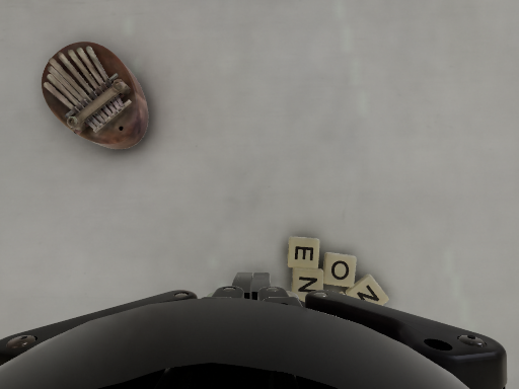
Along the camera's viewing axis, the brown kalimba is 16.8 centimeters out.
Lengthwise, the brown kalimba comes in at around 7.3 centimeters.
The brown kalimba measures 5.1 centimeters across.
